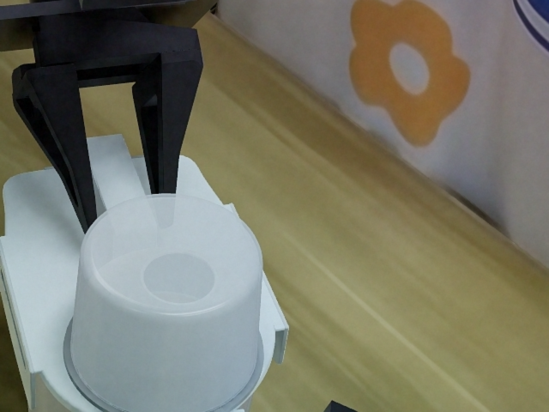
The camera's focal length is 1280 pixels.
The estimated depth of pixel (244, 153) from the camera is 0.900 m.
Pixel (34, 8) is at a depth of 0.548 m.
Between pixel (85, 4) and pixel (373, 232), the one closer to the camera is pixel (85, 4).
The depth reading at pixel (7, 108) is 0.906 m.
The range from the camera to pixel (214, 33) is 1.004 m.
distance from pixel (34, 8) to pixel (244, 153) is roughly 0.364 m
